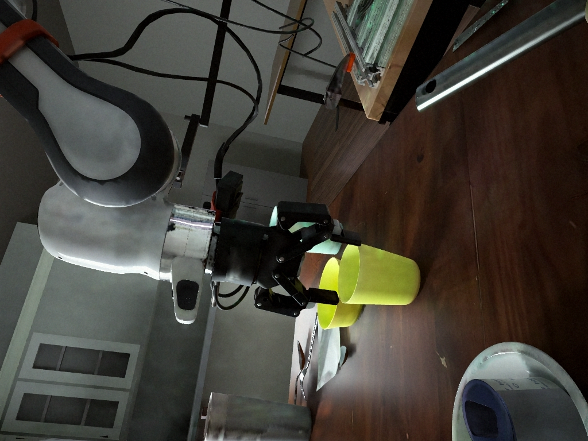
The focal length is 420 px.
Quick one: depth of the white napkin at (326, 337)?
82.5 centimetres, roughly.
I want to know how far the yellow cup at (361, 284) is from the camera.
I'd say 48.4 centimetres.
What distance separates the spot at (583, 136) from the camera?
31.6 centimetres, roughly.
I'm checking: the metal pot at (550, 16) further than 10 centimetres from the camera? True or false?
true
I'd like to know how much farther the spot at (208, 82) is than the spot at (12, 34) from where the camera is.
That's about 90.0 centimetres.
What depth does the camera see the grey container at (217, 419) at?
Maybe 77.8 centimetres.
